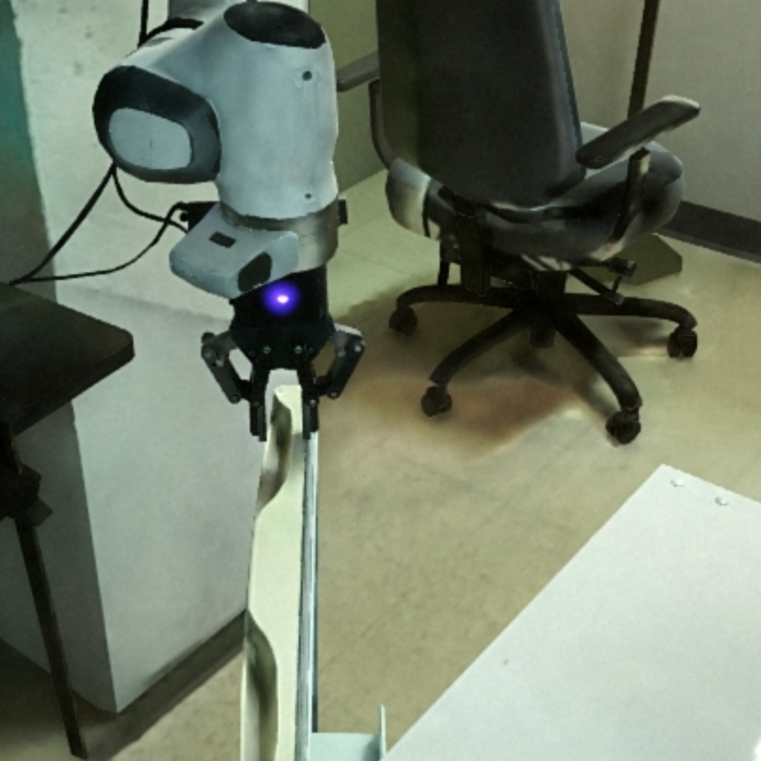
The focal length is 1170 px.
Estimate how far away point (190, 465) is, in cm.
172.1
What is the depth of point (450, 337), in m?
2.721
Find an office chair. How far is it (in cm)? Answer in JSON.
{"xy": [513, 177], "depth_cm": 194.6}
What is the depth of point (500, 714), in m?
0.756
